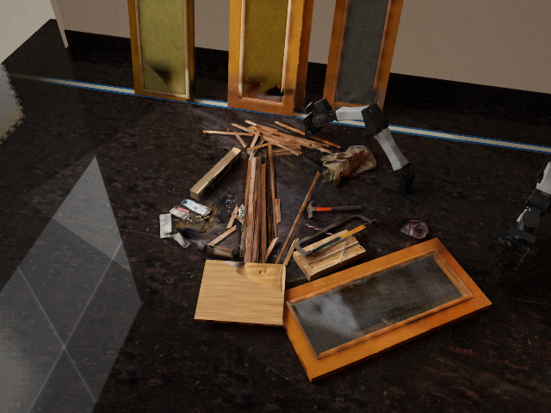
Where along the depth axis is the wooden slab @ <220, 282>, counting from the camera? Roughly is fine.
Approximately 2.0 meters.

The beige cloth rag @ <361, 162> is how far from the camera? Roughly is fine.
Depth: 2.6 meters.

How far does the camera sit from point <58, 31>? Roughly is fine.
Its depth is about 3.5 meters.

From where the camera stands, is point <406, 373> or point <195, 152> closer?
Closer: point <406, 373>

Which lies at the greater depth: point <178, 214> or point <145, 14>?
It would be point <145, 14>.

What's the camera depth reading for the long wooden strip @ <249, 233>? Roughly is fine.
Estimated at 2.2 meters.

